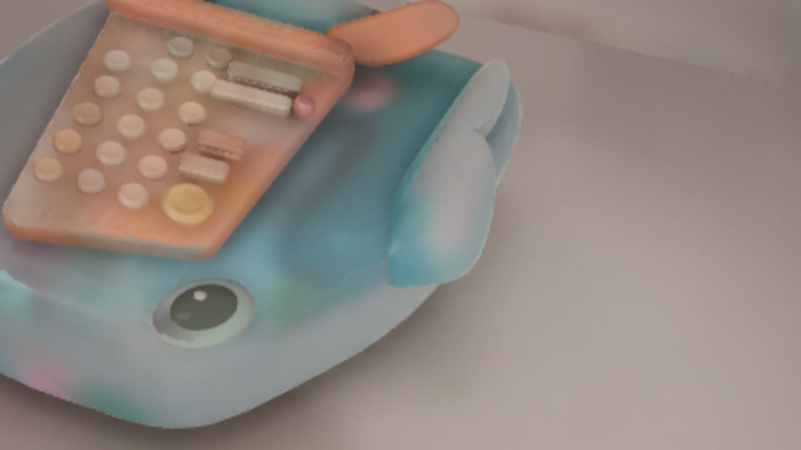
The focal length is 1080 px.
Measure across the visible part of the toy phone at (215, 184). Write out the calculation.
Actual size ≈ 16.1 cm
Edge pixels: (74, 9), (352, 355)
Size in the image = √((352 − 74)² + (355 − 9)²) = 444 px
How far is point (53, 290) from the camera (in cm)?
32.7
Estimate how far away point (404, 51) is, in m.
0.384
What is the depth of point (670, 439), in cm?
41.4
